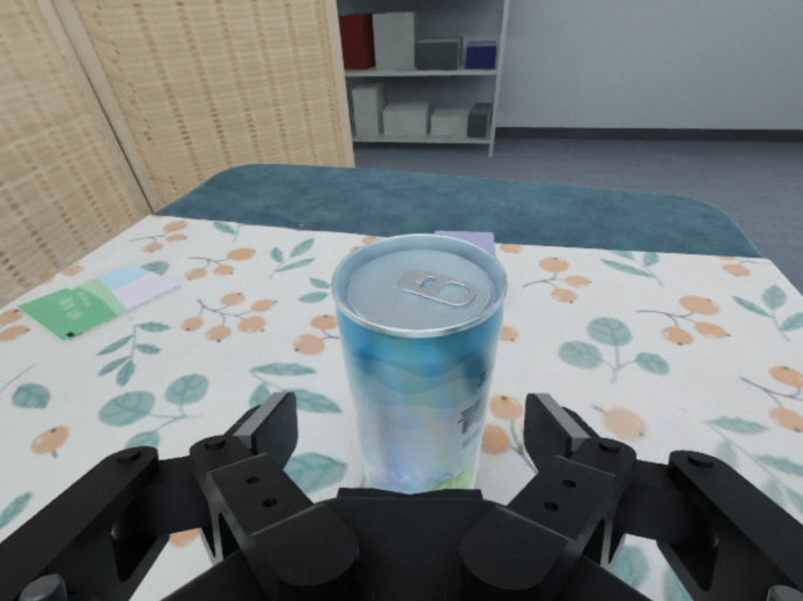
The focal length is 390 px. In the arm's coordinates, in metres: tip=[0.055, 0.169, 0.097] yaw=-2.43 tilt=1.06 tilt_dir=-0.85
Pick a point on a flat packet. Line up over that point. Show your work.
Flat packet: pixel (70, 305)
Spot straight below the gripper: (413, 506)
Error right in the picture ~ -0.320 m
Error up in the picture ~ 0.192 m
Picture right, in the arm's axes = (cos(yaw), sin(yaw)) = (cos(-2.43), sin(-2.43)) = (-0.757, -0.653)
Picture up, in the arm's axes = (-sin(yaw), cos(yaw)) = (0.653, -0.757)
Move = error right * picture right + error up * picture up = -0.320 * (-0.757, -0.653) + 0.192 * (0.653, -0.757) = (0.368, 0.064) m
Goal = tip + move = (0.055, 0.169) + (0.368, 0.064) = (0.423, 0.233) m
Length of the move = sqrt(0.368**2 + 0.064**2) = 0.374 m
Lined up before the move (within 0.02 m)? 0.374 >= 0.02, so no
